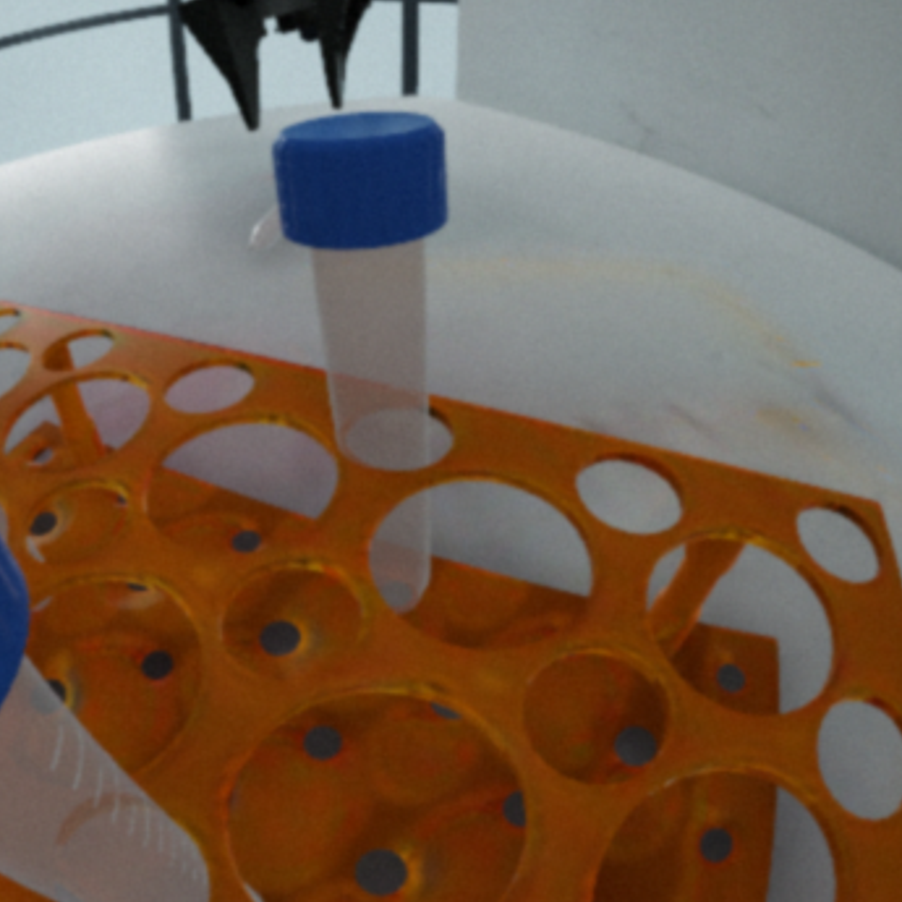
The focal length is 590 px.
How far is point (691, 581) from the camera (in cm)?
9.2
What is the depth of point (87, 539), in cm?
13.1
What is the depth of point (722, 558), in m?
0.08
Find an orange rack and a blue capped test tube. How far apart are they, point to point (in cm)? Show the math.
Orange rack: at (231, 696), depth ≈ 5.9 cm
Blue capped test tube: at (372, 351), depth ≈ 7.6 cm
Difference across the image ≈ 4.3 cm
Depth difference = 7.6 - 5.9 = 1.7 cm
Straight-line distance = √(difference across the image² + depth difference²) = √(4.3² + 1.7²) = 4.6 cm
